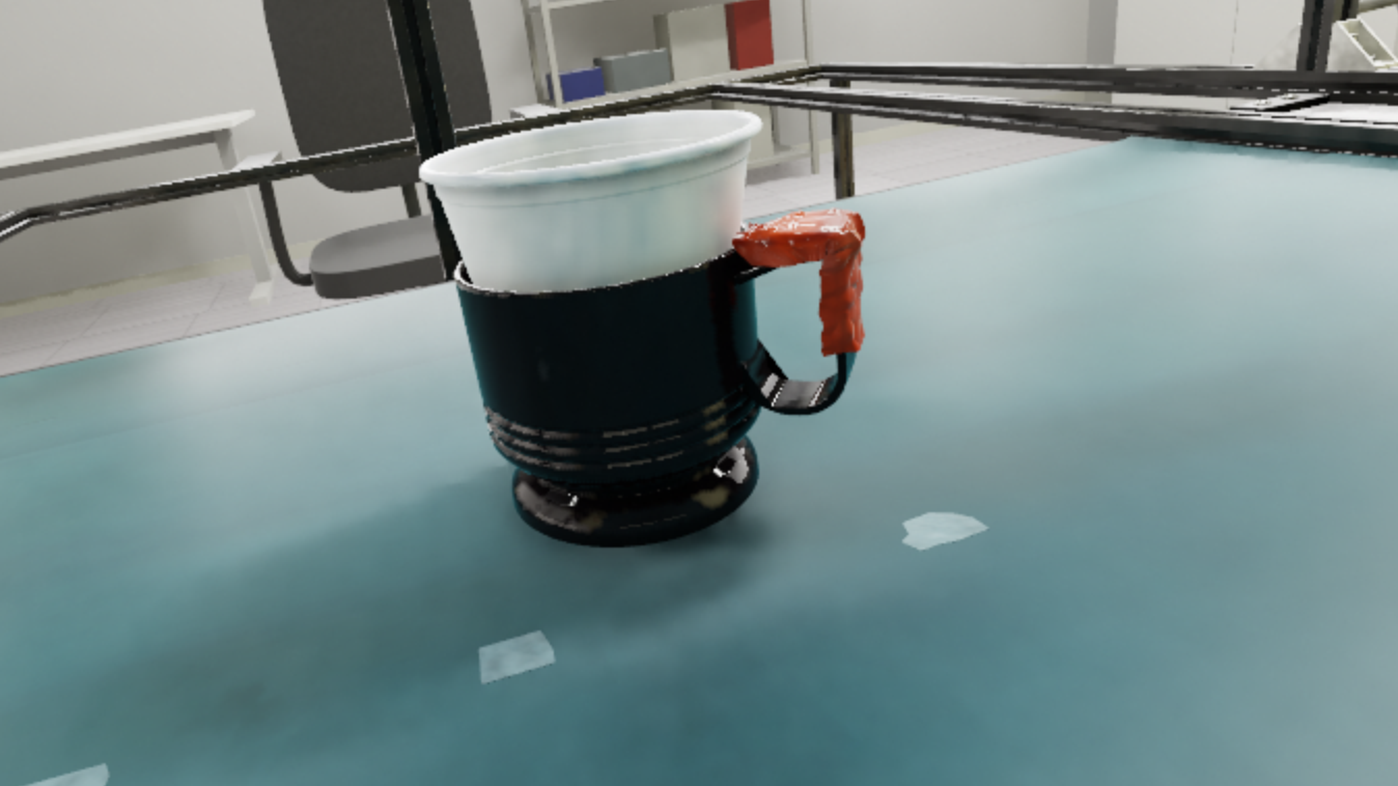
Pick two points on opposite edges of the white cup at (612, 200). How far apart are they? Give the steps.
Actual span ~ 6.6 cm
Opposite edges: (450, 224), (744, 182)
Span in pixels = sqrt((744 - 450)**2 + (224 - 182)**2) = 297 px
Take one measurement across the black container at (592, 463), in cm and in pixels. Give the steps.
Actual span ~ 8.7 cm
Opposite edges: (485, 413), (856, 358)
Span in pixels = sqrt((856 - 485)**2 + (413 - 358)**2) = 375 px
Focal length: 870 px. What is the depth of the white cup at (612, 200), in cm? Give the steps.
Depth = focal length * actual span / span in pixels = 870 * 6.6 / 297 = 19.3 cm
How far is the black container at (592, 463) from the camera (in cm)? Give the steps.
Depth = focal length * actual span / span in pixels = 870 * 8.7 / 375 = 20.2 cm
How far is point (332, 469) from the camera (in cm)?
27.2
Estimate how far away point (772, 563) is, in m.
0.193
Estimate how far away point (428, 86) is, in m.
0.451
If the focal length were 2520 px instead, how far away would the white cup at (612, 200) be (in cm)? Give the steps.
Depth = focal length * actual span / span in pixels = 2520 * 6.6 / 297 = 56.0 cm
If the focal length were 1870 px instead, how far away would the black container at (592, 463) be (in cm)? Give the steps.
Depth = focal length * actual span / span in pixels = 1870 * 8.7 / 375 = 43.4 cm
